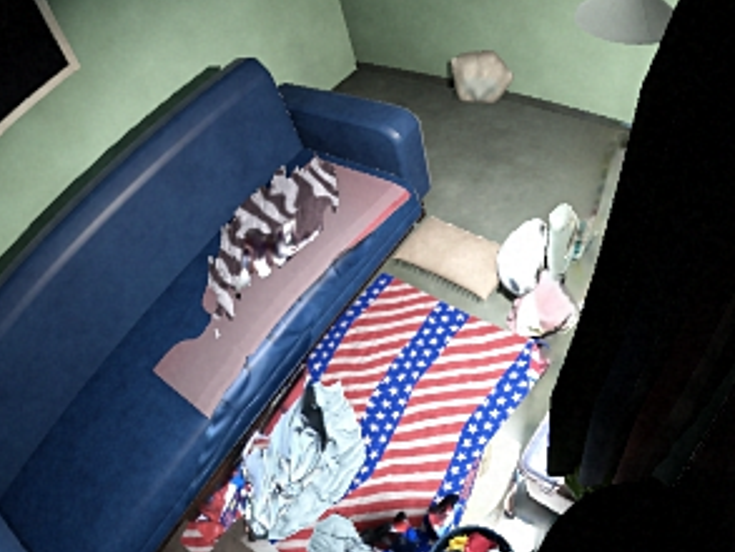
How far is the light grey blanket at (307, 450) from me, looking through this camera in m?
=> 1.80 metres
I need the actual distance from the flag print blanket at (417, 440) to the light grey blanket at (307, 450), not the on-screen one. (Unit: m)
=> 0.36 metres
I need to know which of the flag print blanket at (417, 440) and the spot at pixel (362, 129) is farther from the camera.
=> the spot at pixel (362, 129)
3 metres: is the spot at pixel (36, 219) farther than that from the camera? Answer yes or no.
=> no
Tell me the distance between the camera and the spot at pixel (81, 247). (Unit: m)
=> 1.75 metres
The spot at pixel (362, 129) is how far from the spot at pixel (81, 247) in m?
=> 1.06 metres
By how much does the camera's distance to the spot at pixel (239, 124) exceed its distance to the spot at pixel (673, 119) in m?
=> 1.50 metres
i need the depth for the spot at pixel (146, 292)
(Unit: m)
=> 2.00 metres
